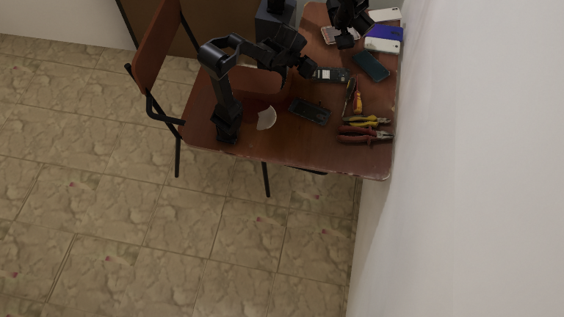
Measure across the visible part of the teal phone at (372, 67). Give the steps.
True size ~ 14.8 cm
Opposite edges: (357, 52), (384, 79)
Size in the image = sqrt((384 - 357)**2 + (79 - 52)**2) = 38 px
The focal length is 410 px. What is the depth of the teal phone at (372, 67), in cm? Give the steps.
Distance = focal length * true size / size in the image = 410 * 14.8 / 38 = 159.7 cm
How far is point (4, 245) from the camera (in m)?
1.864
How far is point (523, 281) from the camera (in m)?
0.456
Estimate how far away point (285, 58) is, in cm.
130.9
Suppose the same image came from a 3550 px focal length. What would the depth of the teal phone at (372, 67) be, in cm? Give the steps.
Distance = focal length * true size / size in the image = 3550 * 14.8 / 38 = 1382.6 cm
